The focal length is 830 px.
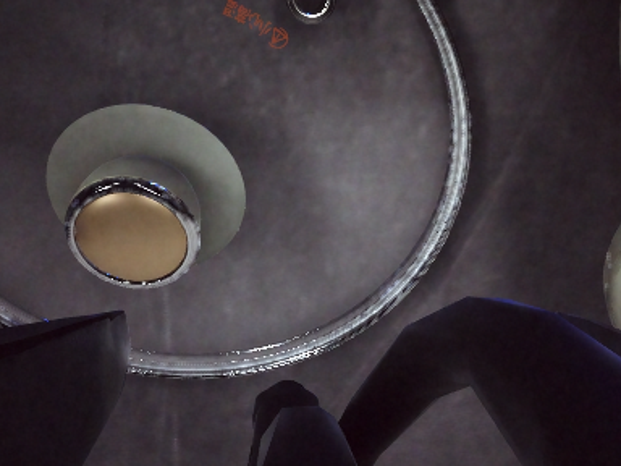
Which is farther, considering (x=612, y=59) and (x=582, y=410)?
(x=612, y=59)

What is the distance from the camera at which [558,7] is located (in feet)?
0.97

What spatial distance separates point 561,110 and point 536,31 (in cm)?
3.5

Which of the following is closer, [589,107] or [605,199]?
[589,107]

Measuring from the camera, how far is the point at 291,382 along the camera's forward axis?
0.11m

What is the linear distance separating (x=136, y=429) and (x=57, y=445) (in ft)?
0.94

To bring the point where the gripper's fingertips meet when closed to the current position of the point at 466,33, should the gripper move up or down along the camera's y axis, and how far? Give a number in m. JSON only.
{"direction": "up", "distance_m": 0.094}

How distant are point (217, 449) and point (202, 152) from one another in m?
0.20

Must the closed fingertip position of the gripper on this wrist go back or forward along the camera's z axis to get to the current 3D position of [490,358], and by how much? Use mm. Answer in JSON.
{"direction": "back", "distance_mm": 155}

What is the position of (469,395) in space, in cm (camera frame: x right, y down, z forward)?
(7.9, 8.1, 40.9)

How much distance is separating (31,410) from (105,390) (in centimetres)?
3.1

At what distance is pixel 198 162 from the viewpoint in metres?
0.29

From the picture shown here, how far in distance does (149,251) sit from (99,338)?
109 mm

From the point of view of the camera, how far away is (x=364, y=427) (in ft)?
0.22

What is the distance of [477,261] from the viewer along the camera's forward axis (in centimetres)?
36.1

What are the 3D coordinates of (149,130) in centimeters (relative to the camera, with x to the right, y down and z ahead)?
(-5.5, -3.5, 28.7)

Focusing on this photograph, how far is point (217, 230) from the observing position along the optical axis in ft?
1.02

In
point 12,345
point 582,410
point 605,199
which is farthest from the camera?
point 605,199

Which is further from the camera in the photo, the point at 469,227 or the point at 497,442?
the point at 497,442

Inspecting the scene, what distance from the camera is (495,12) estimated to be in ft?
0.97

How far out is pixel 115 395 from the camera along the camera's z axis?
181 millimetres

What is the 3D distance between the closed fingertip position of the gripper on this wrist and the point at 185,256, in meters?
0.10

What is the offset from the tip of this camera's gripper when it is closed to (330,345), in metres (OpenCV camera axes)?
(0.007, 0.030, 0.181)

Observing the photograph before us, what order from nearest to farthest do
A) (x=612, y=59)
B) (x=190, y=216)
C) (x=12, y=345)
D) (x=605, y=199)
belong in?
(x=12, y=345)
(x=190, y=216)
(x=612, y=59)
(x=605, y=199)

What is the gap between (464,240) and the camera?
0.35 meters

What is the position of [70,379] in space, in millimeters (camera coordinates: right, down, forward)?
(-46, 28, 160)

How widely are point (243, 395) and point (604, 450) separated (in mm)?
393
